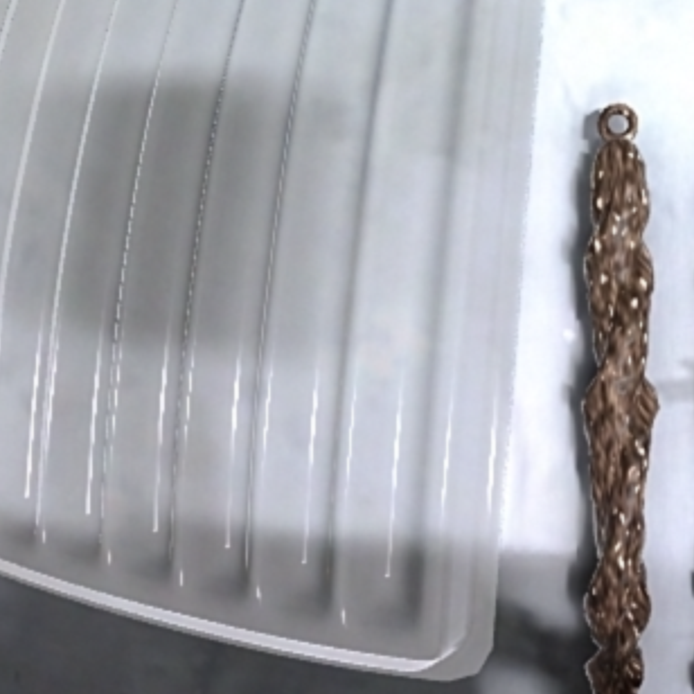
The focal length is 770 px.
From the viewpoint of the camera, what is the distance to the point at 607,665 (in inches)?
4.42

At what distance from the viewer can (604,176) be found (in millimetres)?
115

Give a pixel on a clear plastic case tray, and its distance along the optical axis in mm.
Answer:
[75, 140], 140 mm

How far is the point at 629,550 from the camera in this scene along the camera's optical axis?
0.366 ft

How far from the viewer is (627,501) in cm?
11.1

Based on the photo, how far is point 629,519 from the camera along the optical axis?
0.362 ft

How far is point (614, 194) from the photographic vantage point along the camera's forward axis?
0.11m

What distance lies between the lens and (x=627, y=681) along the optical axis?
0.369 ft

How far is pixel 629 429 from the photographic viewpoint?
0.11m

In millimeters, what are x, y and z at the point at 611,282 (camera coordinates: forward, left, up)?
(113, -41, 10)
